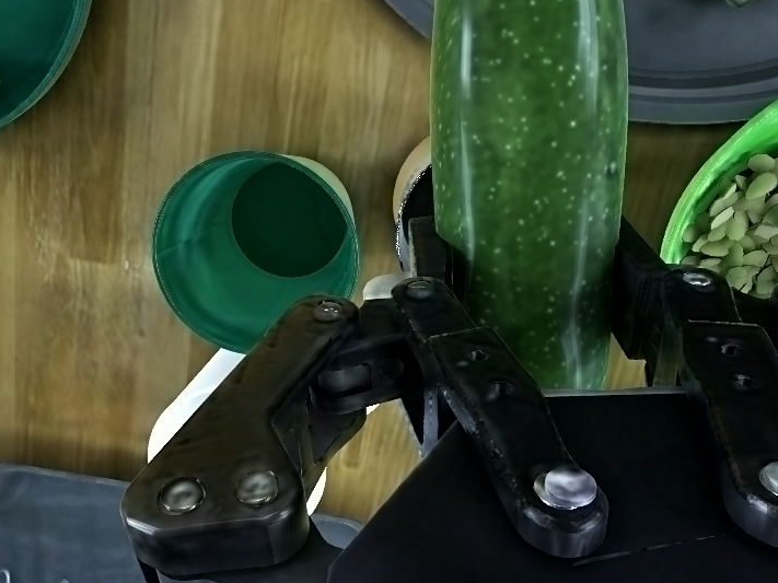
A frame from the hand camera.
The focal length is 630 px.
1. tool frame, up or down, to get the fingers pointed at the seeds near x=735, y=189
down
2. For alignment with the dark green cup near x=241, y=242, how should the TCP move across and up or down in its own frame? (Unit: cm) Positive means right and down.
[-10.0, 5.5]
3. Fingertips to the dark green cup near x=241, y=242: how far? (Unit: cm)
16.1
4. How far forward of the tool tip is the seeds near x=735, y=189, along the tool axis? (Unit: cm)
10.7
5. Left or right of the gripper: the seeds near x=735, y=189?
right
